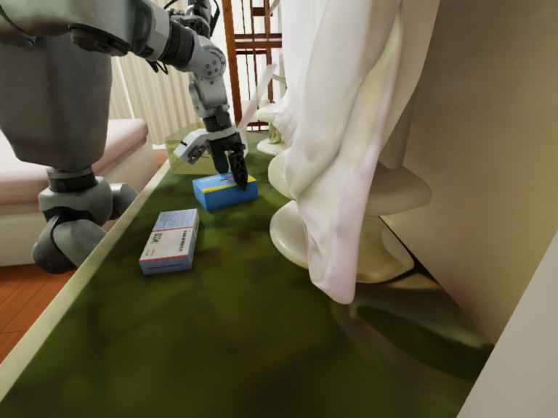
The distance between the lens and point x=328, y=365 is 25 cm.
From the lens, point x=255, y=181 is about 54 cm away.
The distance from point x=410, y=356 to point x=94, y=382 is 28 cm.
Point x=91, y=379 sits 24 cm from the camera.
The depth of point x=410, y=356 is 25 cm.
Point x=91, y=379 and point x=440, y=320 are 34 cm apart.
